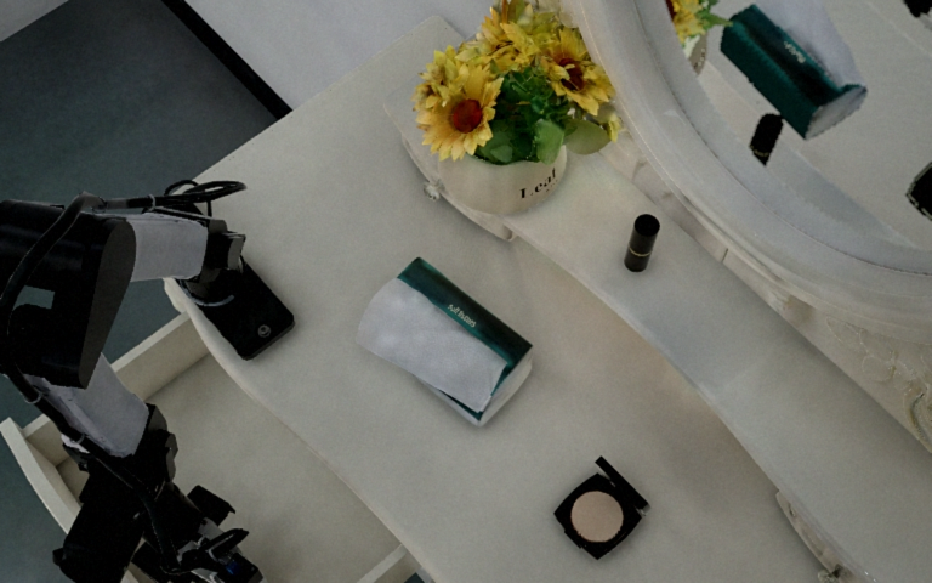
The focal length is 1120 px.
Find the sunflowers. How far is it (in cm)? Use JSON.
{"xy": [528, 79], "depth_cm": 100.8}
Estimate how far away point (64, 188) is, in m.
2.148
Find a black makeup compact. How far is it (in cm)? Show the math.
Position in the image: (590, 507)
Edge pixels: (576, 488), (625, 537)
Apparent size = √((625 - 576)² + (537 - 488)²) = 69 px
Physical size ≈ 6.7 cm
Distance = focal length · physical size / apparent size = 1120 · 6.7 / 69 = 108.8 cm
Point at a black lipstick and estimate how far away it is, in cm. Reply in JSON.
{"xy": [647, 230], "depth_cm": 104.7}
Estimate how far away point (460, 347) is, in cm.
109.3
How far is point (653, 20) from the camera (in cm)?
99.5
